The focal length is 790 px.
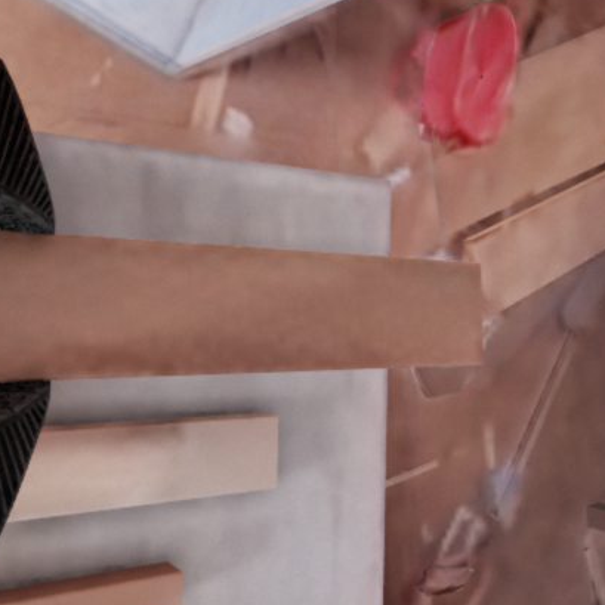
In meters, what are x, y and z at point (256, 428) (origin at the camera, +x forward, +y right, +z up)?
(0.288, -0.017, -0.046)

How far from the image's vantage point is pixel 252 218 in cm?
29.9

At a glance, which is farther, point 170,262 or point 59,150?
point 59,150

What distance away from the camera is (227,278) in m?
0.221

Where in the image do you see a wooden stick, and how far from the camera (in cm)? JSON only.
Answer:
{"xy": [230, 453], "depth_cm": 28.2}

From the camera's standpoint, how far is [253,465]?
0.288 metres

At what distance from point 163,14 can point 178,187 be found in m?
1.068

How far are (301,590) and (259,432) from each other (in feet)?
0.233

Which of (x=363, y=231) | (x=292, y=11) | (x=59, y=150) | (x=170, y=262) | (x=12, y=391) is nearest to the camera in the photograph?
(x=12, y=391)

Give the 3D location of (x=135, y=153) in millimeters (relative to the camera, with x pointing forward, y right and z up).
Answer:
(272, -58, 52)

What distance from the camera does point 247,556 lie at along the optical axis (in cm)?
29.8

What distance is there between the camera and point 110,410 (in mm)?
267

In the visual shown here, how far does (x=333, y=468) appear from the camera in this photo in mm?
321

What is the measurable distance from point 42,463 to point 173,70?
112.3cm

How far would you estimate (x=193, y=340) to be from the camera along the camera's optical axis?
0.701ft

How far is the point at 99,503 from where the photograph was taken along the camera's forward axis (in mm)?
255

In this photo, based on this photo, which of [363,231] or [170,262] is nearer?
[170,262]

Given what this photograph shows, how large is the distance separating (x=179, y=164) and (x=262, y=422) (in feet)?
0.321
